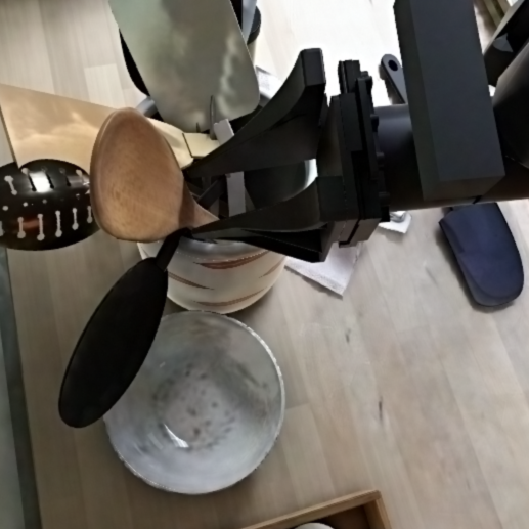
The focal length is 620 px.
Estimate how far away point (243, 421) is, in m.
0.529
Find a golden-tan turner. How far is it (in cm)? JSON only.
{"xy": [59, 137], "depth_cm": 37.8}
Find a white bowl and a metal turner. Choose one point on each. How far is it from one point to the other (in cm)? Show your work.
White bowl: pixel (229, 404), depth ≈ 53.9 cm
Metal turner: pixel (172, 48), depth ≈ 42.5 cm
Difference across the image ≈ 27.4 cm
Depth difference = 53.9 - 42.5 = 11.4 cm
Distance = √(difference across the image² + depth difference²) = √(27.4² + 11.4²) = 29.7 cm
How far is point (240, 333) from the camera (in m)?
0.523
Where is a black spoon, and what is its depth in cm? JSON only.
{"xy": [106, 369], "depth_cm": 38.6}
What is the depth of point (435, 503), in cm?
53.5
